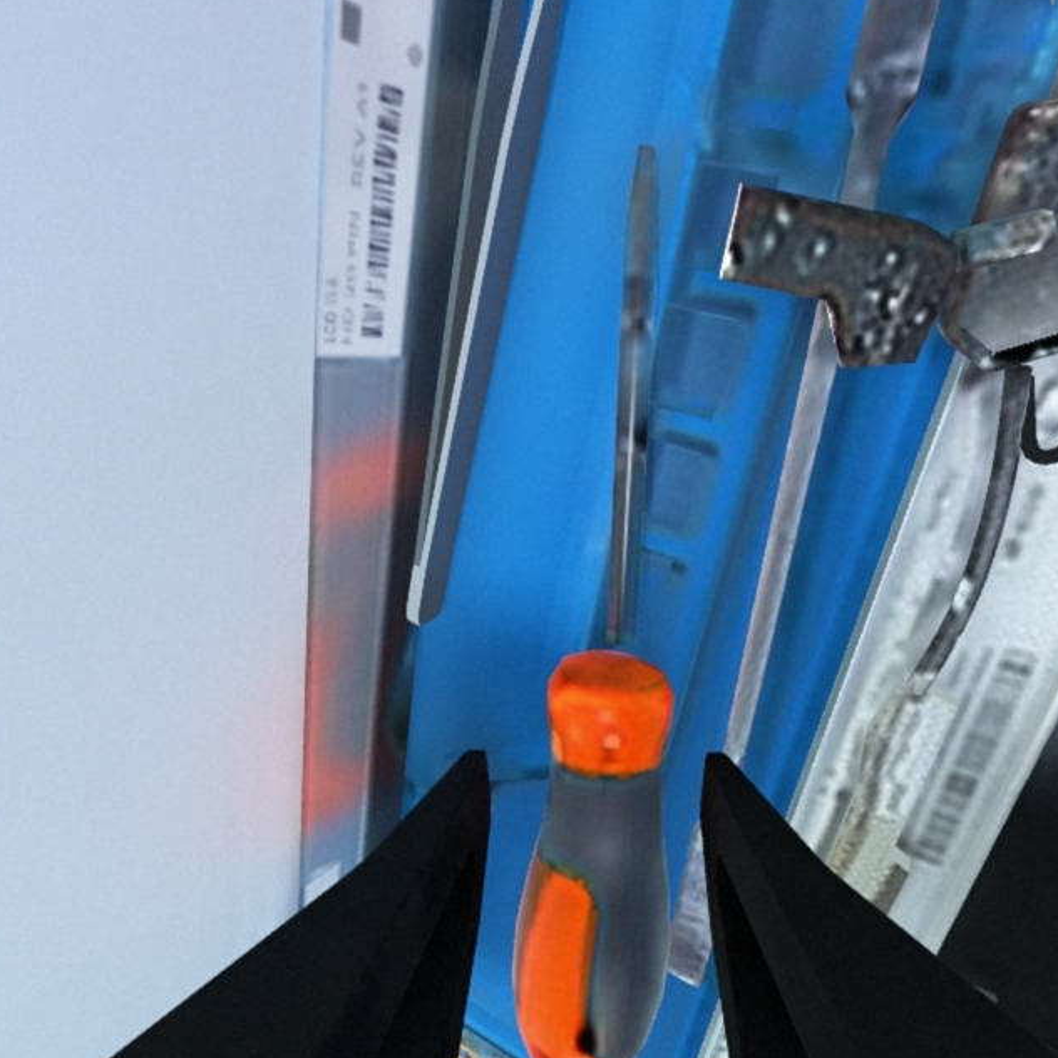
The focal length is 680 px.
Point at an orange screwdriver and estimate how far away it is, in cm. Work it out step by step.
Position in the image: (590, 824)
Opposite edges: (531, 863), (667, 880)
Size in pixels = √((667 − 531)² + (880 − 863)²) = 137 px
Real size ≈ 2.2 cm
Distance = focal length × real size ÷ size in pixels = 680 × 2.2 ÷ 137 = 10.9 cm
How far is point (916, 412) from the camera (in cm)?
8.7
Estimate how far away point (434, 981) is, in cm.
8.9
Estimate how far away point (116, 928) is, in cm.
10.6
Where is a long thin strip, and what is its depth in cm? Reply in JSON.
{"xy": [479, 282], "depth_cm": 9.9}
